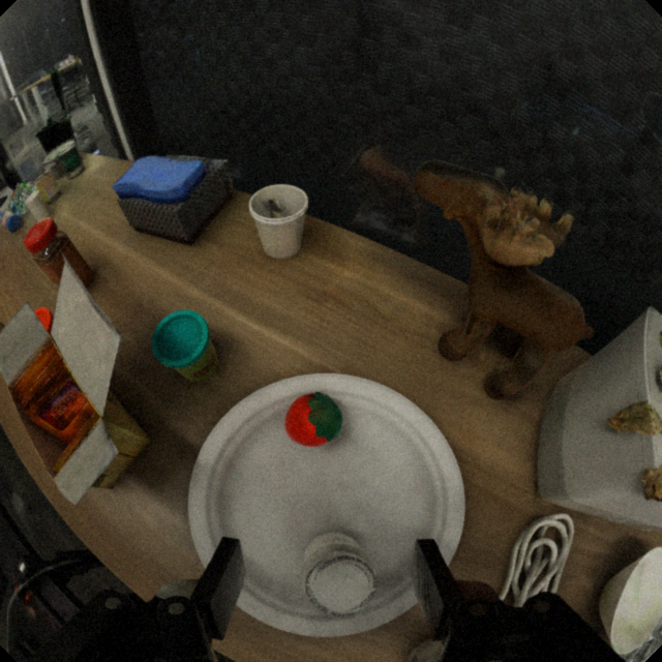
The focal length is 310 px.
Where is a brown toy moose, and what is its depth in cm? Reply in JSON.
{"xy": [506, 288], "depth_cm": 20.4}
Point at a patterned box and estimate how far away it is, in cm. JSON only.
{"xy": [184, 229], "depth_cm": 32.4}
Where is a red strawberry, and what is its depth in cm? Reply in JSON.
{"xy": [314, 426], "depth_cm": 21.6}
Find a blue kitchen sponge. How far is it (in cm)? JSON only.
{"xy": [173, 184], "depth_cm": 28.7}
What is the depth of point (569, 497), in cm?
18.3
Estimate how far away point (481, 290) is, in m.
0.219
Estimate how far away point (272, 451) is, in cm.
24.5
